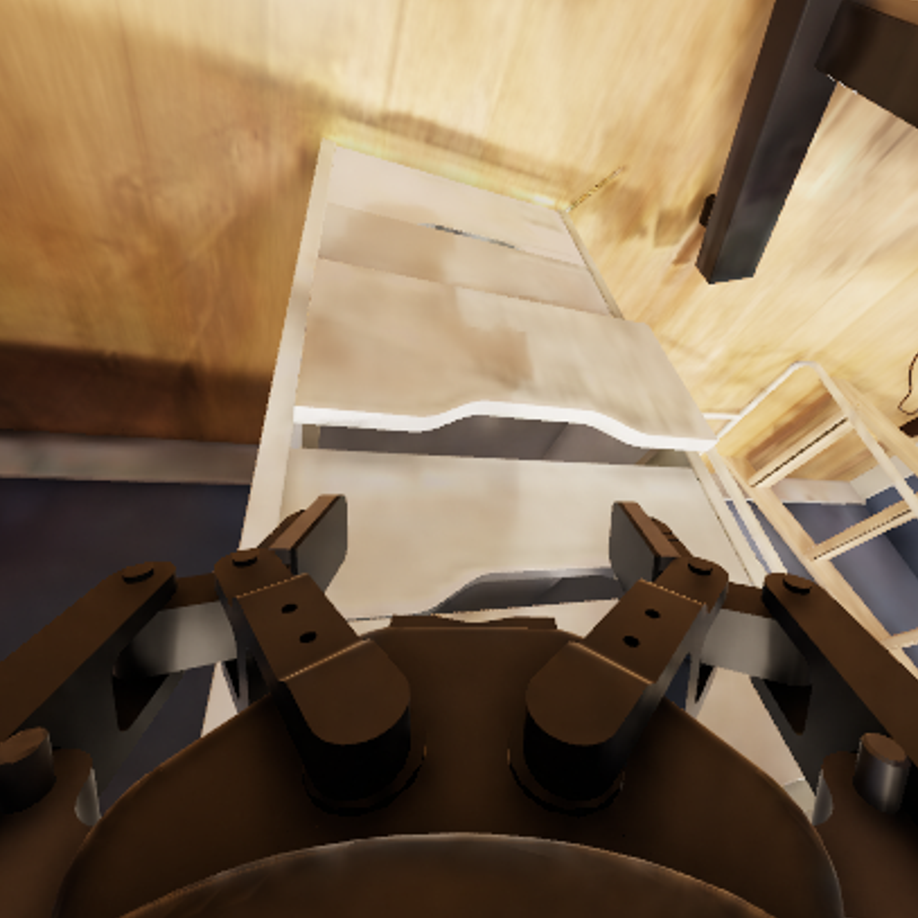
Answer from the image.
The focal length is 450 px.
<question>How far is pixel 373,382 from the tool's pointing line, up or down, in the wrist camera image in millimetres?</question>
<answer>Just 26 millimeters up.</answer>
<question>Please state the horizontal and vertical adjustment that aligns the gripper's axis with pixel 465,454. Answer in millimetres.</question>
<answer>Shift 30 millimeters to the left and 109 millimeters down.</answer>
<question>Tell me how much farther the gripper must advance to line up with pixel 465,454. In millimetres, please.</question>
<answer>Close to 429 millimeters.</answer>
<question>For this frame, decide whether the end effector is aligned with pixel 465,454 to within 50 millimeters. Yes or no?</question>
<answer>no</answer>
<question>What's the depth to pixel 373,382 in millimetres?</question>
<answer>Close to 288 millimeters.</answer>
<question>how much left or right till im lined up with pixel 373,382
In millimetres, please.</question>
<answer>It comes to 72 millimeters to the left.</answer>
